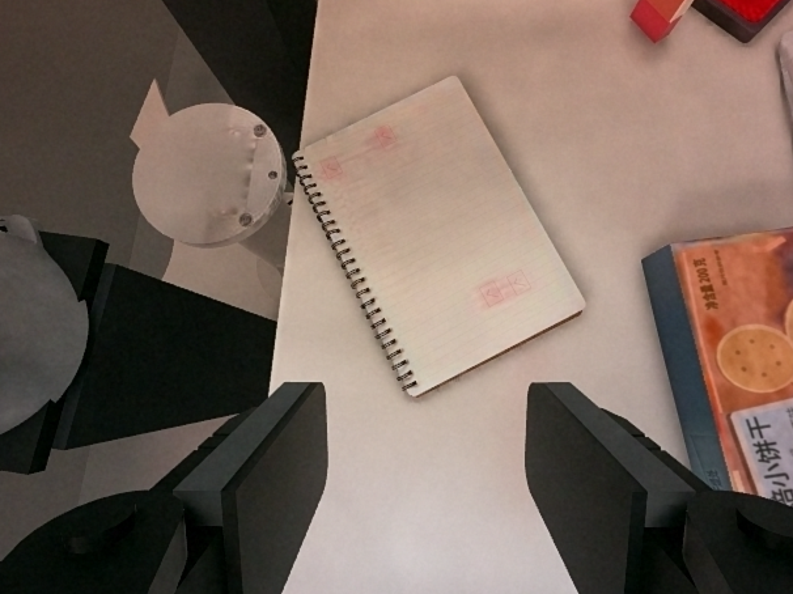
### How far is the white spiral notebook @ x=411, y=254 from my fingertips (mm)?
Around 234 mm

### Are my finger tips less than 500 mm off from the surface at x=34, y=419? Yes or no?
Yes

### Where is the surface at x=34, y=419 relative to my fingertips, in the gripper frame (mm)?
270 mm to the left, 85 mm down, 197 mm forward

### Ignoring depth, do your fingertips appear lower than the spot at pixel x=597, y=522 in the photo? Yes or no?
No

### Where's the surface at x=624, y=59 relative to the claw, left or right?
Right

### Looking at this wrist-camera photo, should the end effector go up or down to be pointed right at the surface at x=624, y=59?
Up

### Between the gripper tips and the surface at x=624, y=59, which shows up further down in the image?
The gripper tips

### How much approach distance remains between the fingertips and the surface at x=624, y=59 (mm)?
Around 292 mm

